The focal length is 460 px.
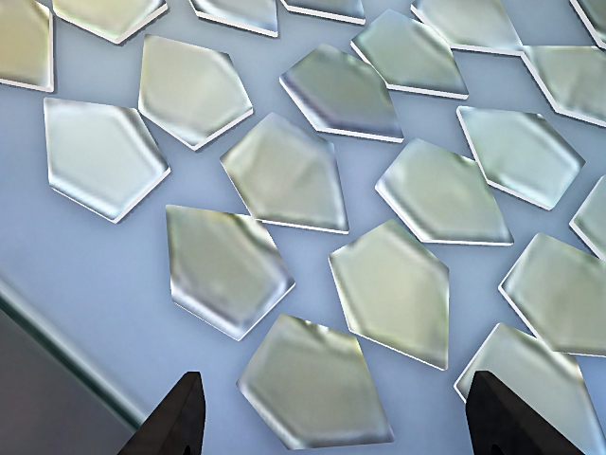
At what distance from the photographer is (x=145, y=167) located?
7.13 inches

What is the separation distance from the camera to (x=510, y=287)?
6.83 inches

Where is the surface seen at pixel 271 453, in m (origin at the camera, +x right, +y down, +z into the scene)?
(-0.011, 0.079, 0.160)

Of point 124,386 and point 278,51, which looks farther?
point 278,51

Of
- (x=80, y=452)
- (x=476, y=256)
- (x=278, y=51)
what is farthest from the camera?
(x=278, y=51)

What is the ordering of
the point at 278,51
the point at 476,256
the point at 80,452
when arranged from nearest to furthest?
1. the point at 80,452
2. the point at 476,256
3. the point at 278,51

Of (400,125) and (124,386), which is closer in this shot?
(124,386)

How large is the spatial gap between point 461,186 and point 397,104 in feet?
0.155

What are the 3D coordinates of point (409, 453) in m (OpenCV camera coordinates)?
(0.037, 0.079, 0.160)

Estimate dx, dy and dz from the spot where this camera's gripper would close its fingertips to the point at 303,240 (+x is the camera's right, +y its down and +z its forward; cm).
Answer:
(-0.8, -3.3, 7.2)

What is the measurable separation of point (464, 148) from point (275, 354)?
11.9 cm

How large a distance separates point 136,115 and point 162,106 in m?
0.011

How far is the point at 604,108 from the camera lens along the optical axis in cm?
20.7

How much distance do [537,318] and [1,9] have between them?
0.248 meters

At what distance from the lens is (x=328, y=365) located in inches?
6.46

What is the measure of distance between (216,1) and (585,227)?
185mm

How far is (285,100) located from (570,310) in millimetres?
140

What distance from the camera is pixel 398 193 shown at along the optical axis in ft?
0.597

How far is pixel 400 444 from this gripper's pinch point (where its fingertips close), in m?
0.071

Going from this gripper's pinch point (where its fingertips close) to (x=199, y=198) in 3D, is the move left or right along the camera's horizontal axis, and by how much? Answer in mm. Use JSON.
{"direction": "left", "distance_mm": 49}

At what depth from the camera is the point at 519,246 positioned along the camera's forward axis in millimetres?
184

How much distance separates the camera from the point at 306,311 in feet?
0.568

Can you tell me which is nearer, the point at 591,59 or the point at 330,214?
the point at 330,214

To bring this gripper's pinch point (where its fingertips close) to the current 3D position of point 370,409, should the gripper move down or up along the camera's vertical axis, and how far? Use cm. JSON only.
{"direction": "down", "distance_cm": 2.6}

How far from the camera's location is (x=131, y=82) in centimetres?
19.4

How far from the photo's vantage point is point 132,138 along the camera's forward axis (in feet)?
0.601

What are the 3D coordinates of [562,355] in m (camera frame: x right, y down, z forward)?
(0.094, 0.047, 0.167)
